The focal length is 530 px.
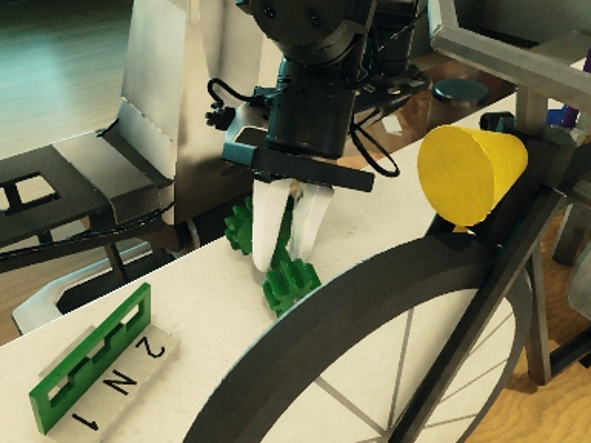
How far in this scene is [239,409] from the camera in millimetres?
150

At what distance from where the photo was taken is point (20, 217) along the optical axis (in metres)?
0.535

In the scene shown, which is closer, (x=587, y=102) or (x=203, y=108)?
(x=587, y=102)

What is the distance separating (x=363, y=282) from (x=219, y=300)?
272 millimetres

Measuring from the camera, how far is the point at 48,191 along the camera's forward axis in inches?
82.40

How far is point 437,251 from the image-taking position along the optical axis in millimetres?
169

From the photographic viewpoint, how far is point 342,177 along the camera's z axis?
0.390 metres

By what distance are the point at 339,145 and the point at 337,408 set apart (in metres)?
0.238

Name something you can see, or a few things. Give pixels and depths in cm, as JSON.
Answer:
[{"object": "gear shift gate", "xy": [99, 368], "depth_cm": 33.5}]

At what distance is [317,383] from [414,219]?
36.2 centimetres

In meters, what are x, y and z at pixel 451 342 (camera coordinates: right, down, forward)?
(0.056, 0.043, 0.187)

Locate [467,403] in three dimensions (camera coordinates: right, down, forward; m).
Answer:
(0.080, 0.085, 0.243)

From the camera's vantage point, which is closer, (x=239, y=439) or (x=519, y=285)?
(x=239, y=439)

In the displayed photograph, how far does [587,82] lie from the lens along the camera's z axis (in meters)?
0.137

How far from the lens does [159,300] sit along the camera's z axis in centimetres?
41.4

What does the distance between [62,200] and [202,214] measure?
175 millimetres

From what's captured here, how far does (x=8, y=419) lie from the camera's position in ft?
1.089
